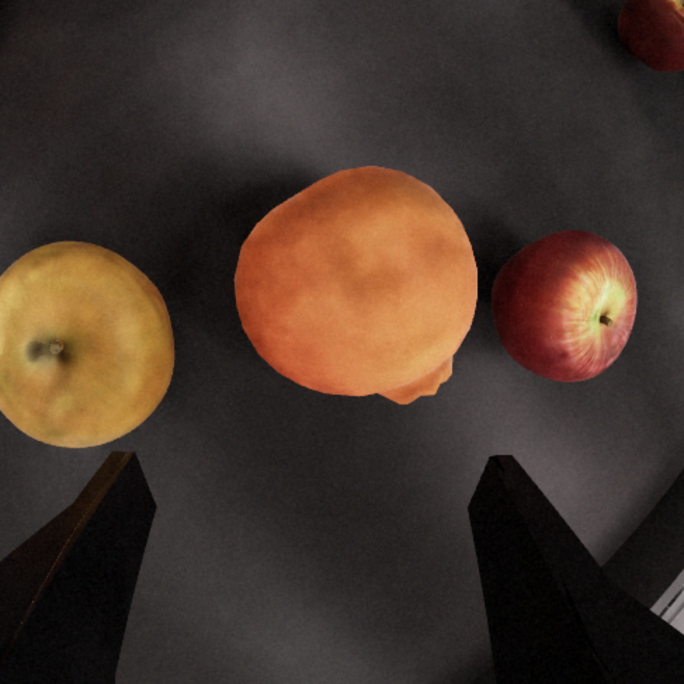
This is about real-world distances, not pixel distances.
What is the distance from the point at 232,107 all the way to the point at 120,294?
12.6 cm

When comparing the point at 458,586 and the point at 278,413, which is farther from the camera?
the point at 458,586

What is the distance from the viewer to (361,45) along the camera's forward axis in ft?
0.716

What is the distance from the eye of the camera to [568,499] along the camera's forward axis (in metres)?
0.285

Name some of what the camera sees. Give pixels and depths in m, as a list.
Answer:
- orange tangelo (347, 284): 0.138 m
- yellow apple (51, 360): 0.135 m

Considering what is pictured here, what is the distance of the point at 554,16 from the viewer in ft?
0.812

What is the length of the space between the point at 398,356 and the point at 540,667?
0.352 feet

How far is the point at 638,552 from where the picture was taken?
29.4cm

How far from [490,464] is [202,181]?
7.37 inches

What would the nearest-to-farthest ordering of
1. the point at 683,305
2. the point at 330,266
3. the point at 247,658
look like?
the point at 330,266 < the point at 247,658 < the point at 683,305

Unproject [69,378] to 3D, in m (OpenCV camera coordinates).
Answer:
(-0.096, 0.012, 0.135)

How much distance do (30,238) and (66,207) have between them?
26 mm

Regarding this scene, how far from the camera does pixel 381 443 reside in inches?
9.58

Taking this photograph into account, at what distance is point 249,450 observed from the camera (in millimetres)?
226

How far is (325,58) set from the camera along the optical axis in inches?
8.43

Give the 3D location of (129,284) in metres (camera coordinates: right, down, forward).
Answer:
(-0.077, -0.021, 0.147)

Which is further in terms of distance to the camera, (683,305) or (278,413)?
(683,305)

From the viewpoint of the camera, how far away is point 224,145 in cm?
20.7
